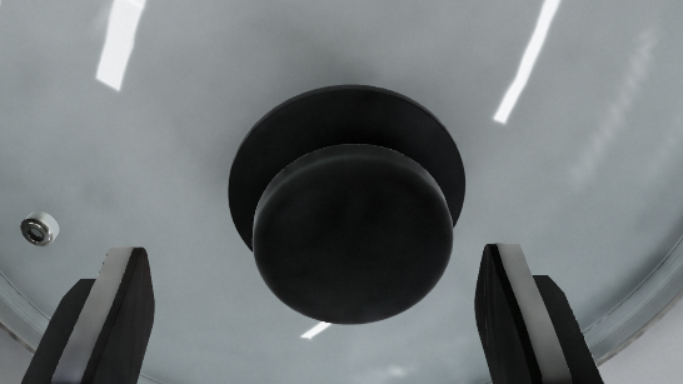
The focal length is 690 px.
Operator: Q: lateral offset of pixel (6,383) from the end effector's fingertips. Reply in plain English.
Robot: The lateral move that lines the hand up with pixel (6,383) is 0.110 meters to the left.
Operator: does the gripper need to shift left to line up with pixel (438,144)
Robot: nope
Operator: Are the gripper fingertips closer than 0.01 meters to pixel (275,121)?
Robot: nope
